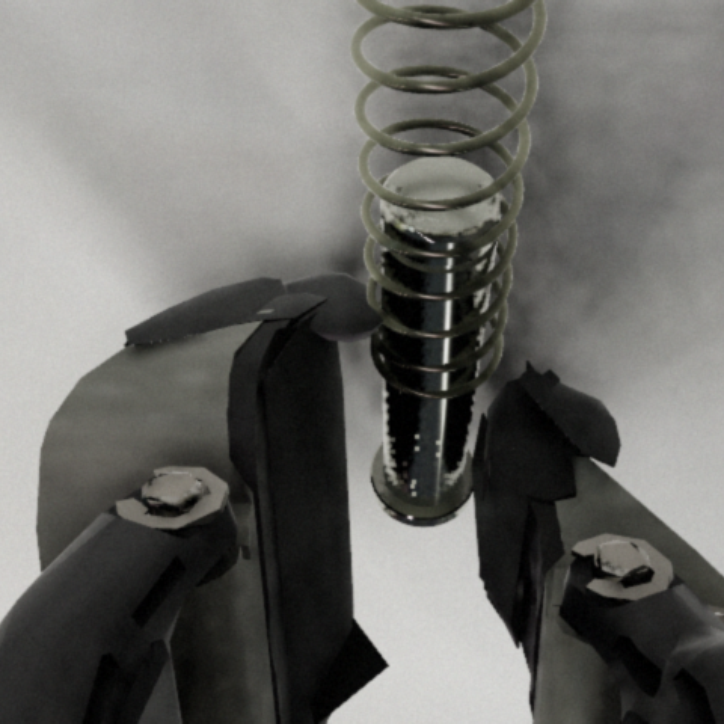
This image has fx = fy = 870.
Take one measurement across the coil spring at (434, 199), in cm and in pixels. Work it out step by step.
Real size: about 1.6 cm
Edges: (363, 199), (523, 199)
Size in the image = 523 - 363 = 160 px
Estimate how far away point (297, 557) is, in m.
0.097
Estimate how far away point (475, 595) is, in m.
0.179
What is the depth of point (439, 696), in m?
0.225
